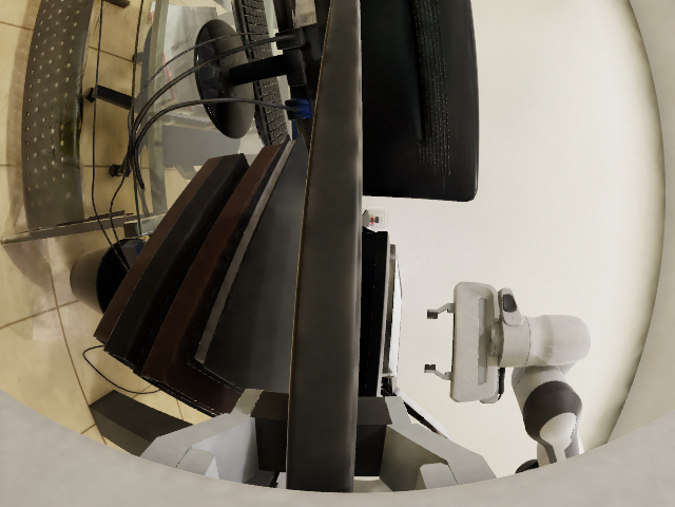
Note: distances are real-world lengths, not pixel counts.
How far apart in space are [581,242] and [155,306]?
1.81 metres

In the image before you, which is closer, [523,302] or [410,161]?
[410,161]

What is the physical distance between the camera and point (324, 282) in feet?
0.23

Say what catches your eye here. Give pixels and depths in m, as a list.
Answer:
- black bound volume (323,303): 0.067 m

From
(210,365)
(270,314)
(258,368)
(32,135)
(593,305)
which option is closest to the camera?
(210,365)

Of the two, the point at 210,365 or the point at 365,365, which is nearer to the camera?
the point at 210,365

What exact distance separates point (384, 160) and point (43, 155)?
745 millimetres

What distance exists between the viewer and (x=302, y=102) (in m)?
0.44

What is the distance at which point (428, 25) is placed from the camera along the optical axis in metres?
0.32

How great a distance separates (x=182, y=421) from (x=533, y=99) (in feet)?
6.73

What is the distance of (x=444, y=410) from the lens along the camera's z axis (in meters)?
1.65

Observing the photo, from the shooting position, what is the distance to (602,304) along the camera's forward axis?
51.40 inches

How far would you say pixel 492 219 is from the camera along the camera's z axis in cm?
141.9

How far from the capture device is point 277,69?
410 mm

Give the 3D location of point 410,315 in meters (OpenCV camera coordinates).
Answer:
(0.392, 0.330, 1.607)

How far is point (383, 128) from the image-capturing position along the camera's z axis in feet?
1.39

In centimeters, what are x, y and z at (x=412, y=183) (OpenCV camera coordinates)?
(11.9, -11.1, 47.2)

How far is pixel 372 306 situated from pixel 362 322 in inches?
1.26
